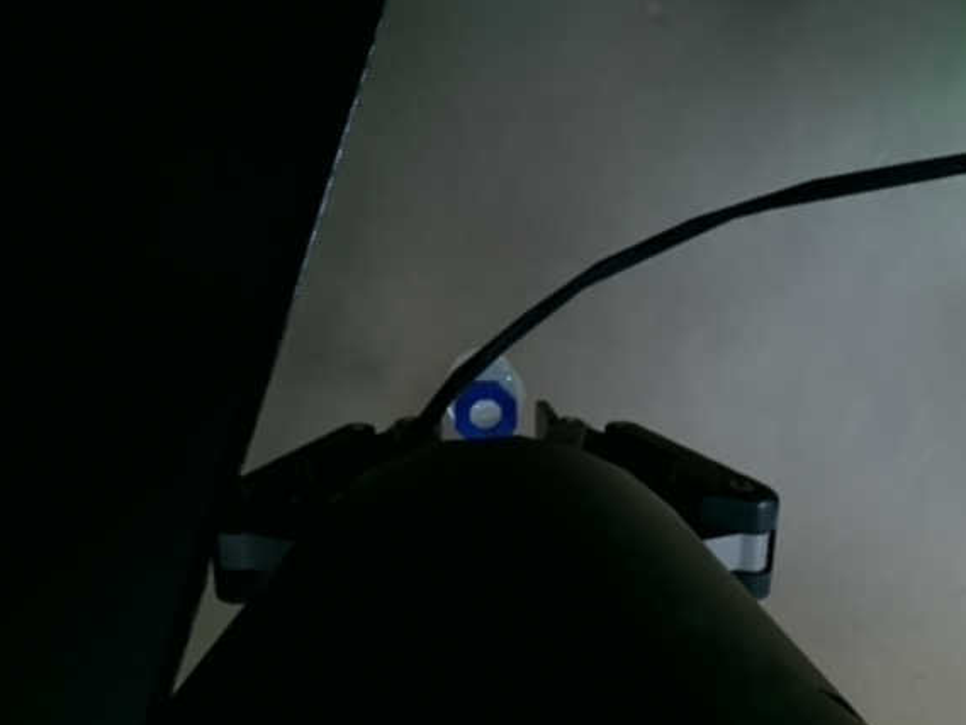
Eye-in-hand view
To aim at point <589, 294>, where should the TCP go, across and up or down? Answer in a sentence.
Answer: Slide 8.6 cm right and 7.4 cm up.
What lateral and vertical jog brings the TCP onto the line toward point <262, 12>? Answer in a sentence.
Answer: Go 13.7 cm left and 23.9 cm up.
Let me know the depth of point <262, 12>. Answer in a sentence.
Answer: The camera is 19.9 cm from point <262, 12>.
